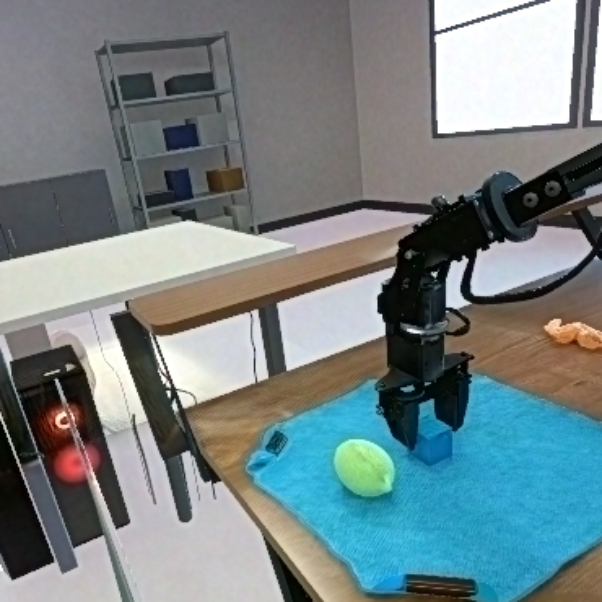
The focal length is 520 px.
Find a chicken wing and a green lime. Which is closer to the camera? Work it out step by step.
Chicken wing: pixel (589, 335), depth: about 61.4 cm
Green lime: pixel (358, 475), depth: about 41.8 cm
Depths: 41.8 < 61.4
Closer: green lime
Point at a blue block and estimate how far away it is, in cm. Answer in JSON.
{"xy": [440, 448], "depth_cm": 46.1}
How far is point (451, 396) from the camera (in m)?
0.462
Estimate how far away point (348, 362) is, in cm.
68.7
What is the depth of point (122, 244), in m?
1.795
